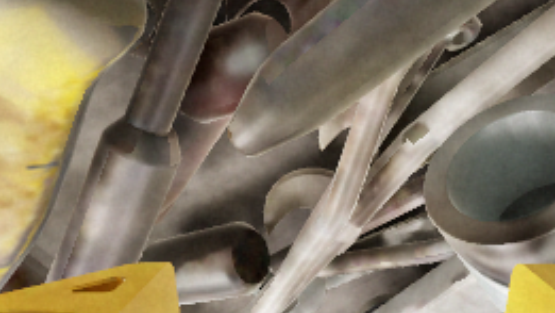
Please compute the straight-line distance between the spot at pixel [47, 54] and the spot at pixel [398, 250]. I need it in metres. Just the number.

0.105

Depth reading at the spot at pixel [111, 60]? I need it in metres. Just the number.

0.097

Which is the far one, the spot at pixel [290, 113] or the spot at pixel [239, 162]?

spot at pixel [239, 162]

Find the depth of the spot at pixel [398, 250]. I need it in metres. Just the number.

0.164

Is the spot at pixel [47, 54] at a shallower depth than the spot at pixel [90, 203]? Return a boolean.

True

